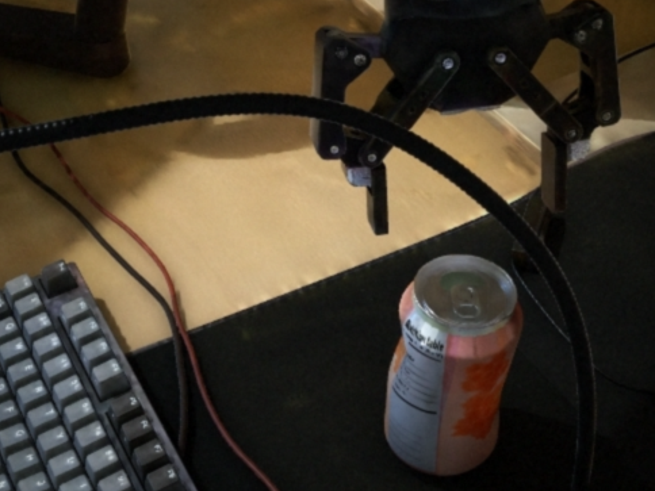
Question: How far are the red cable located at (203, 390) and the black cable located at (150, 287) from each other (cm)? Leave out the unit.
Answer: 10.4

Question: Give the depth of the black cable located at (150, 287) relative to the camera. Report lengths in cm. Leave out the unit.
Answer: 81.0

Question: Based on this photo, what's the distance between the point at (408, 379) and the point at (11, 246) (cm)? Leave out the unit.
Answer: 33.2

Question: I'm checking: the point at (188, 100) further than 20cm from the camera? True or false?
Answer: True

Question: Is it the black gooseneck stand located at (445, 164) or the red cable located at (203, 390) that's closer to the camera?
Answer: black gooseneck stand

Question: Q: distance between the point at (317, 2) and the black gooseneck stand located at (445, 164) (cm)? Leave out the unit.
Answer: 67.2

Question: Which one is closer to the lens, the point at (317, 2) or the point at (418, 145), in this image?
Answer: point at (418, 145)

